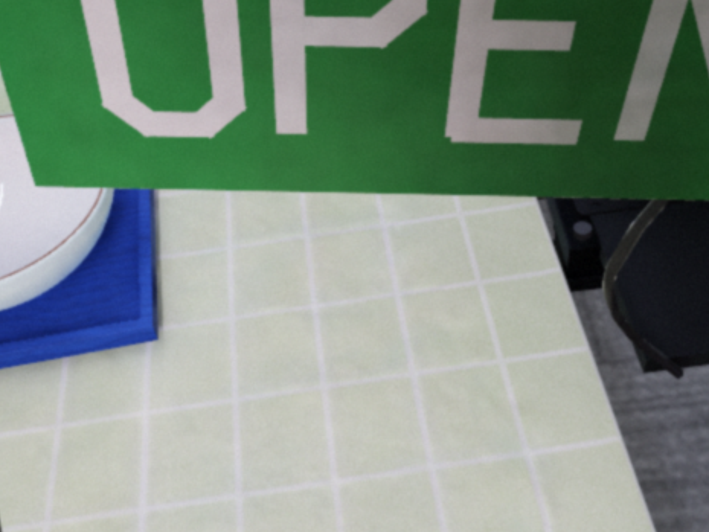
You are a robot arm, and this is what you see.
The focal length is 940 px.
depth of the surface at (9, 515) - 381 millimeters
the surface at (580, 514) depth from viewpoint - 360 millimeters
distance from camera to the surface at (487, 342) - 420 millimeters
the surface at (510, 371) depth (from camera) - 408 millimeters
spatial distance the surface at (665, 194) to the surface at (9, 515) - 348 millimeters
